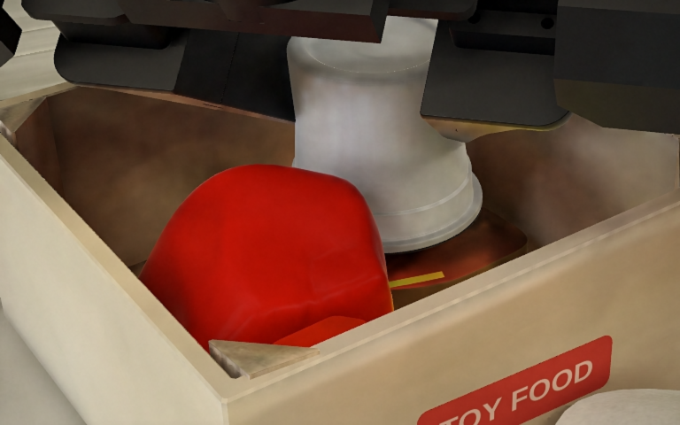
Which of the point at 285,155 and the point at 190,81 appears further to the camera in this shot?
the point at 285,155

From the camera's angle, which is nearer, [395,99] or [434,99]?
[434,99]

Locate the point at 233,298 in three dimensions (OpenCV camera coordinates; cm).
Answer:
(-2.2, 1.8, 28.0)

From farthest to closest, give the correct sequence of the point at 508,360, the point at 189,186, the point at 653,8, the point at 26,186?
the point at 189,186
the point at 26,186
the point at 508,360
the point at 653,8

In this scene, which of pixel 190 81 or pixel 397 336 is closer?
pixel 397 336

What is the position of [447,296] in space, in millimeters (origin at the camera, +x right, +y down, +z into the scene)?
(20, 16, 251)

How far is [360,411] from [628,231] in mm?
67

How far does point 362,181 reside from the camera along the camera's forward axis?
1.037ft

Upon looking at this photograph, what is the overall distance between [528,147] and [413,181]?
45mm

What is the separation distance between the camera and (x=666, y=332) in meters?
0.29

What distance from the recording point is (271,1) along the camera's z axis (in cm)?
23.1

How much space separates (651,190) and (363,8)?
0.370 ft

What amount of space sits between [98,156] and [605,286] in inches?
5.48

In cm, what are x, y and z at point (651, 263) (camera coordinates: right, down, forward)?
(6.5, 1.1, 27.9)

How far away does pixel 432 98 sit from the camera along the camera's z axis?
0.847 feet

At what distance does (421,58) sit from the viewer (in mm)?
312

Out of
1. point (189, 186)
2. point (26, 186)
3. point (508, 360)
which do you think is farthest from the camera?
point (189, 186)

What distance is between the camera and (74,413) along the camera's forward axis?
32.1 centimetres

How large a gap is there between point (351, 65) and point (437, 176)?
0.114 ft

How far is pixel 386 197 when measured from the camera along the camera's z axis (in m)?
0.32

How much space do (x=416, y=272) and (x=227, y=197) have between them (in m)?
0.06

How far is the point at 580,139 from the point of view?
12.92 inches

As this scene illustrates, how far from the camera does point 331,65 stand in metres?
0.31
